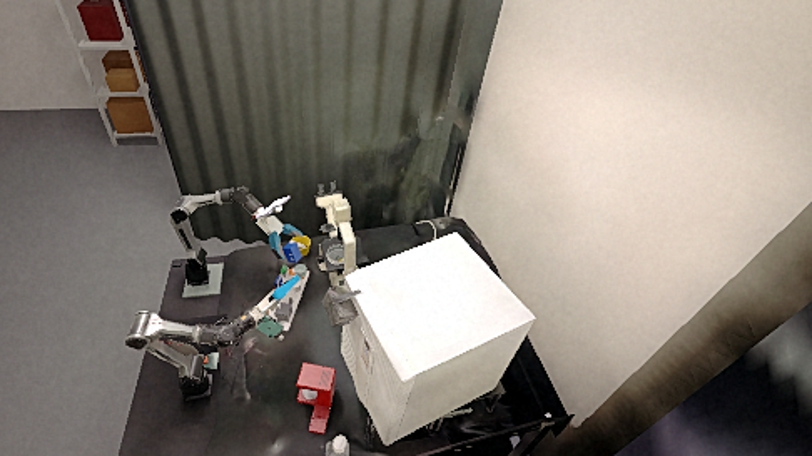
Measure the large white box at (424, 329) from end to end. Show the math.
Physical size ≈ 57.7 cm
Edge pixels: (349, 369), (506, 286)
Size in the image = sqrt((506 - 349)^2 + (369 - 286)^2) = 178 px
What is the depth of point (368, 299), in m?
1.137
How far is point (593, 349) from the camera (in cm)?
156.1
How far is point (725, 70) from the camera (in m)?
1.003
